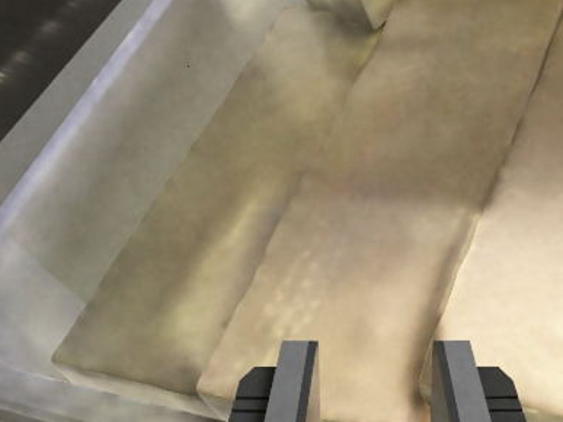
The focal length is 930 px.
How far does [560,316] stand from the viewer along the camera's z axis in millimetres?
251

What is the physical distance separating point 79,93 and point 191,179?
26.7cm

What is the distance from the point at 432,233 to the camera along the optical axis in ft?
0.95

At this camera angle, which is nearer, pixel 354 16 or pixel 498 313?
pixel 498 313

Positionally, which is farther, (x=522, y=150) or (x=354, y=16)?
(x=354, y=16)

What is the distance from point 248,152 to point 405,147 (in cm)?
7.8

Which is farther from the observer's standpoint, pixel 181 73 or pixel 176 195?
pixel 181 73

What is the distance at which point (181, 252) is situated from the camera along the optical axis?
348mm

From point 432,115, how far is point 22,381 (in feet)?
0.55

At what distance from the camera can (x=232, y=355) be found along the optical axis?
11.35 inches

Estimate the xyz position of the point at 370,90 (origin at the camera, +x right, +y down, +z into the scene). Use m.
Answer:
(0.033, -0.045, 0.344)

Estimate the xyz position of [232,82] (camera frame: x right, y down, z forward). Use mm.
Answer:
(-26, -68, 498)

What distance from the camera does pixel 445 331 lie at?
262 mm

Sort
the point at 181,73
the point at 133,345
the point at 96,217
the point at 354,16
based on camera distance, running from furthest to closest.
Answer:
the point at 181,73 > the point at 96,217 > the point at 354,16 > the point at 133,345

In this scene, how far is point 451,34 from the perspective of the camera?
1.149 ft

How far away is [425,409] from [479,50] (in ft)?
0.47

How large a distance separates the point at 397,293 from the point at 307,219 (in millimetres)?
48

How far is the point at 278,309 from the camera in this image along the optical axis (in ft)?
0.96

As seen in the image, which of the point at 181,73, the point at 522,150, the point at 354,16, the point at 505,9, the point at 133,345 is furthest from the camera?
the point at 181,73

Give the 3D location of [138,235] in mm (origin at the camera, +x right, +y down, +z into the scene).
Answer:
(-54, 9, 362)

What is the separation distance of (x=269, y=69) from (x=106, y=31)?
283 mm

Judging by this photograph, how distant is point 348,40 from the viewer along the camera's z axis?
40.1 cm

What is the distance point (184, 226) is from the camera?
1.170 ft
